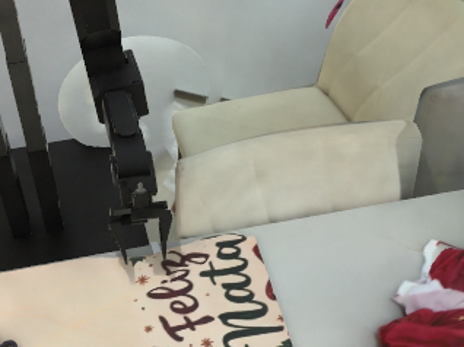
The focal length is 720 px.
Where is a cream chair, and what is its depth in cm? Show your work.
Location: (390, 149)
Opposite edges: (175, 195), (420, 151)
Size in pixels = √((420 - 175)² + (195 - 151)²) = 249 px
Physical size ≈ 47.2 cm
Distance = focal length × physical size / size in pixels = 720 × 47.2 / 249 = 136.5 cm
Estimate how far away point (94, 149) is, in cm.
222.7
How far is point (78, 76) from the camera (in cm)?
200.4
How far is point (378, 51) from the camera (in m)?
1.76
